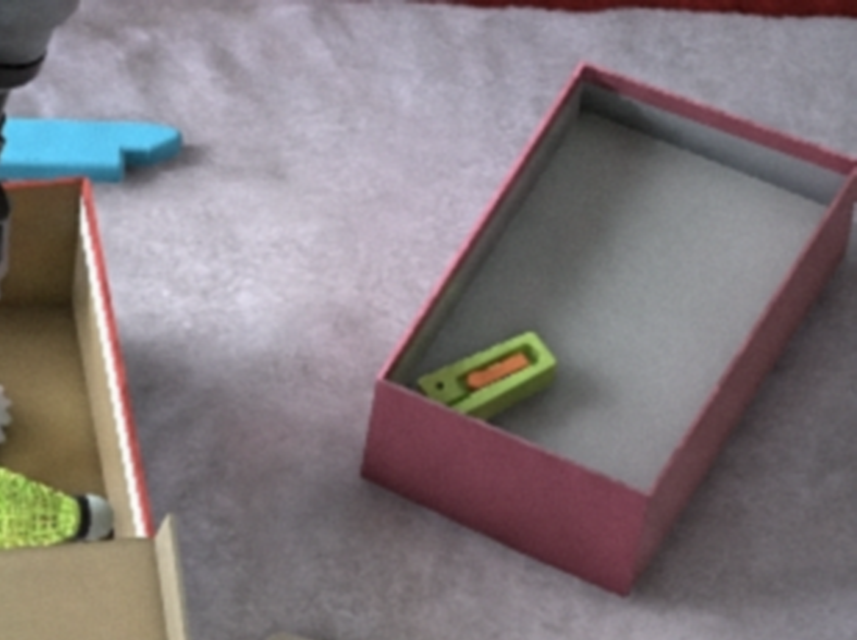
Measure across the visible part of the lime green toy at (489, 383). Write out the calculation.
Physical span ~ 3.3 cm
Edge pixels: (477, 355), (501, 412)
Apparent span = sqrt((501 - 477)**2 + (412 - 355)**2) = 62 px
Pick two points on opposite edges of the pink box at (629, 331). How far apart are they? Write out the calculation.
Physical span ~ 17.4 cm
Edge pixels: (471, 231), (747, 406)
Apparent span = sqrt((747 - 471)**2 + (406 - 231)**2) = 327 px
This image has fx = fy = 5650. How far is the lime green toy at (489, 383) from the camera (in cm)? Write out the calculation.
Depth = focal length * physical span / apparent span = 5650 * 3.3 / 62 = 300.7 cm
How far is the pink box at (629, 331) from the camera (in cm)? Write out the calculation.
Depth = focal length * physical span / apparent span = 5650 * 17.4 / 327 = 300.6 cm
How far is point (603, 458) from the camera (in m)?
2.958
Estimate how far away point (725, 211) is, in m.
3.062
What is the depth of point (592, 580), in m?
2.962
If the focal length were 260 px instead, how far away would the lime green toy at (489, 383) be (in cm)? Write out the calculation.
Depth = focal length * physical span / apparent span = 260 * 3.3 / 62 = 13.8 cm
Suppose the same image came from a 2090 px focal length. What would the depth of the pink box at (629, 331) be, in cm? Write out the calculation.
Depth = focal length * physical span / apparent span = 2090 * 17.4 / 327 = 111.2 cm
